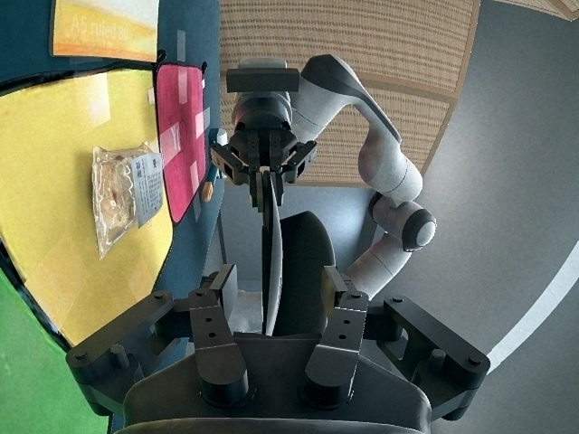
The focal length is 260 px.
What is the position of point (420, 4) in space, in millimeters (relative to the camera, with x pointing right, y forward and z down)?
(471, 640, -767)

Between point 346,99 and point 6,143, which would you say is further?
point 346,99

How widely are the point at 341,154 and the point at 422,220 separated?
61.8 centimetres

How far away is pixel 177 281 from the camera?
44.6 centimetres

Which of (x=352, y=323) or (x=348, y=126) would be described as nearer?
(x=352, y=323)

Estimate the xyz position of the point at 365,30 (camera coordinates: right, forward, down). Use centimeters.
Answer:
(26.5, 73.2, -65.5)

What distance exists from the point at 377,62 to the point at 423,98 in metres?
0.25

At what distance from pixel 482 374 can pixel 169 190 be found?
445mm

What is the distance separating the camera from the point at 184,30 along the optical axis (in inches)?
15.01

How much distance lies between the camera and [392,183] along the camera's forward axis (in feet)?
1.78

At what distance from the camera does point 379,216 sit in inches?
26.57

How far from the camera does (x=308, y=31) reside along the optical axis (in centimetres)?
73.9

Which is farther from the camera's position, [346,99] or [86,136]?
[346,99]

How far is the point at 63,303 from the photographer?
0.475 feet

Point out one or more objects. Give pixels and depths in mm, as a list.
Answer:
- wrapped bread (131,188): 209 mm
- pink cloth (181,80): 411 mm

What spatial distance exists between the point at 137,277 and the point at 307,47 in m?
0.86

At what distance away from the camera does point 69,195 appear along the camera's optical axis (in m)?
0.16

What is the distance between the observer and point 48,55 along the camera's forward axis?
0.11m
